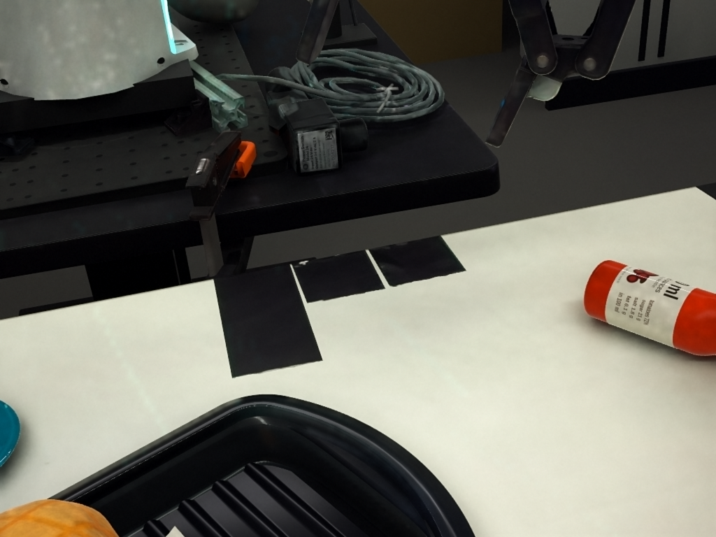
The real-world distance between the black box located at x=294, y=113 and the red sauce bottle located at x=628, y=288 is approximately 31.2 centimetres.
The real-world distance between the point at x=590, y=242 and the point at x=617, y=298 is approximately 10.5 centimetres.
The real-world distance between the point at x=224, y=29 and the point at x=520, y=189 is approximately 149.1 centimetres.
The real-world distance between the point at x=610, y=7 and the point at x=489, y=490 is approximately 21.0 centimetres.
Subtracting the depth of the point at x=590, y=242 from that of the point at x=224, y=29 gives 39.0 centimetres.
From the camera's viewpoint, the farther of the black box located at x=294, y=113 and the red sauce bottle located at x=628, y=288 is the black box.
The point at x=610, y=7 has a depth from the camera of 35.8 centimetres.
The estimated depth of the point at x=520, y=189 from the camera is 235.4 centimetres.
